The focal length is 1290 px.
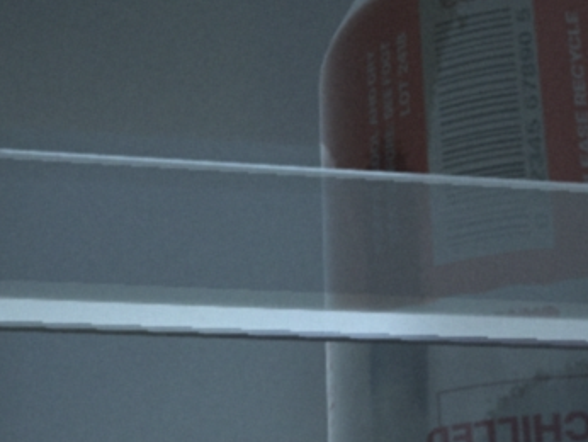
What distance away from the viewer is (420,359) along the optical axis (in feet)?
0.539

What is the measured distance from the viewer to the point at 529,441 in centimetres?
15.3

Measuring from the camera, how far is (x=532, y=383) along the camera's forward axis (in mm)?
156

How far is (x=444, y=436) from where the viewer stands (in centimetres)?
15.8

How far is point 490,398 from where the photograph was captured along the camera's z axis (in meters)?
0.157
